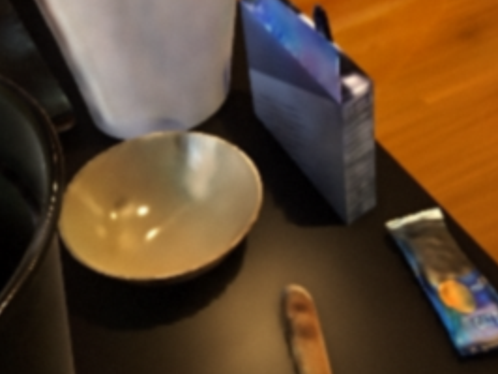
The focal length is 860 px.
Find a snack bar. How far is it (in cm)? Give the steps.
Pixel: (476, 331)
Edges: (429, 297), (476, 269)
Span in pixels = √((476 - 429)² + (297 - 269)²) = 55 px
True span ≈ 4.3 cm
Depth = focal length · true span / span in pixels = 860 · 4.3 / 55 = 67.2 cm
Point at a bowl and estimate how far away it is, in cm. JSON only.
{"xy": [186, 176], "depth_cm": 76.6}
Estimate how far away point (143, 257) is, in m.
0.726
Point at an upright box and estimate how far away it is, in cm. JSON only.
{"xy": [309, 71], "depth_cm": 68.1}
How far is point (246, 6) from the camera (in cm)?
76.7
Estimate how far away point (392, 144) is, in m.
1.912
